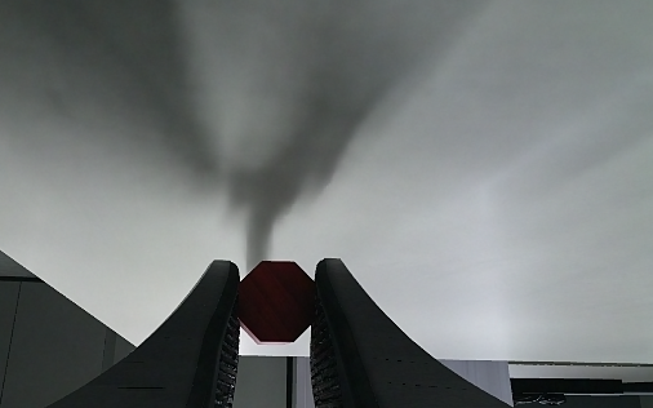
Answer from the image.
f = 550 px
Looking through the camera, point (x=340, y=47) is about eight centimetres away.
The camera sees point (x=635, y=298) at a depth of twenty-seven centimetres.
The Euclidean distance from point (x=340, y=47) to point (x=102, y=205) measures nine centimetres.
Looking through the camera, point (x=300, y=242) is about eighteen centimetres away.
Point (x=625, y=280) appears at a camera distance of twenty-three centimetres.
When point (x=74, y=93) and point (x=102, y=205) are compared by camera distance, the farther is point (x=102, y=205).
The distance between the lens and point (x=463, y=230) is sixteen centimetres.
